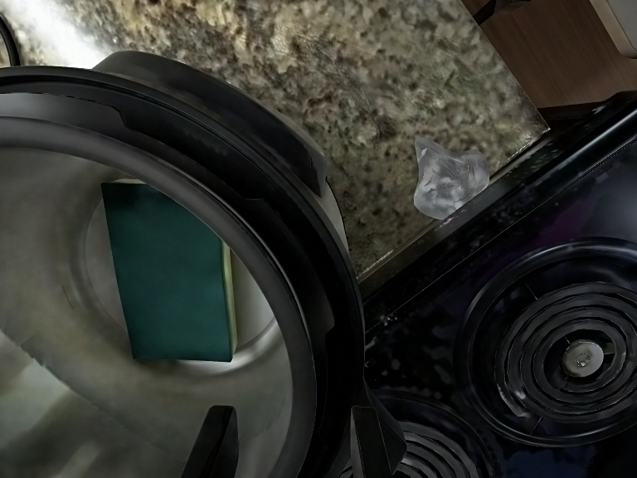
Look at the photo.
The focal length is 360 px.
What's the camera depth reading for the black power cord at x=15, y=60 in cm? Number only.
29.6
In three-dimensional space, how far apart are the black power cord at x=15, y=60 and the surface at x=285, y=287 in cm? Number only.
33.3
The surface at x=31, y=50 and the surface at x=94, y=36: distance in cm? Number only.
5.5
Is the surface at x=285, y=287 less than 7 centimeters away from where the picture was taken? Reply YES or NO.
NO
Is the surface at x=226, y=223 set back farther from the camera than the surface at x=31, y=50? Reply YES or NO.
NO
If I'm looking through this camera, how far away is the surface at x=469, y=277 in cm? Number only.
29.7
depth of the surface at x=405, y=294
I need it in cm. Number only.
29.6
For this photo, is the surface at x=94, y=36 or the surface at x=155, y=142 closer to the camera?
surface at x=155, y=142
